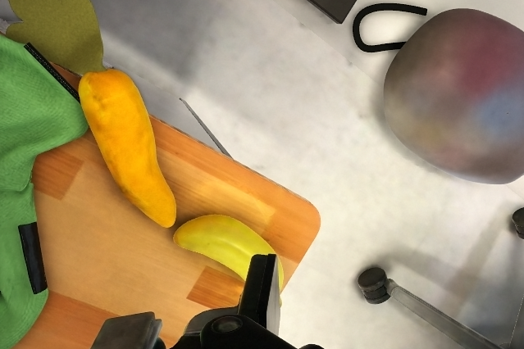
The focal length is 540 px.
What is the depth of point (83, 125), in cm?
33.6
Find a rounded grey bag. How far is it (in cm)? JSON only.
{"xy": [473, 97], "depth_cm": 92.1}
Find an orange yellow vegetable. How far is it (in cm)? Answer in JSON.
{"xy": [123, 136], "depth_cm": 32.1}
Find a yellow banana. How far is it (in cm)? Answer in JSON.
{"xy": [225, 242], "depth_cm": 36.1}
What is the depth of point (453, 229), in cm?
118.7
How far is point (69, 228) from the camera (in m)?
0.356
